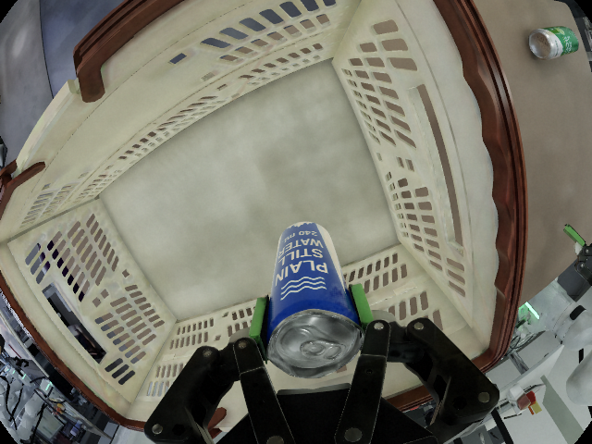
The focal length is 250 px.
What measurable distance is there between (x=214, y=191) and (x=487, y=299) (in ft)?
0.920

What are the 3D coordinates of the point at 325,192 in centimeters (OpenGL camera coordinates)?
(3.3, 3.3, -27.6)

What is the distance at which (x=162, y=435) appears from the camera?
59mm

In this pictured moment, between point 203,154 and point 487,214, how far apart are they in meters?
0.270

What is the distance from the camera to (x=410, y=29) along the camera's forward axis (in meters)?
0.078

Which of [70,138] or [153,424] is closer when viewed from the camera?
[153,424]

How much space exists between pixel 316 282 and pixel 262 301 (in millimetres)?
38

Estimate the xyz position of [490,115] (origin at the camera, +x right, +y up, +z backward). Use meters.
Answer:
(0.069, 0.038, -0.062)

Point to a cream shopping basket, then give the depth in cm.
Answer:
(240, 157), 26.3 cm

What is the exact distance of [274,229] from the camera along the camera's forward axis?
29.2cm

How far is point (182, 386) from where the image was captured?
8.4 centimetres

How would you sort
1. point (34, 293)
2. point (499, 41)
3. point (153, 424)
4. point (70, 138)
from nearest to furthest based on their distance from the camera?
point (153, 424) < point (70, 138) < point (34, 293) < point (499, 41)

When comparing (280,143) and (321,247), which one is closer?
(321,247)

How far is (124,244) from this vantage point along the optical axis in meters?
0.301

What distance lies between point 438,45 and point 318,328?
0.459 ft

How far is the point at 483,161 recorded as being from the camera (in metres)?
0.080

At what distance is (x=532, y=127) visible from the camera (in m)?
0.237

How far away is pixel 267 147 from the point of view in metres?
0.259
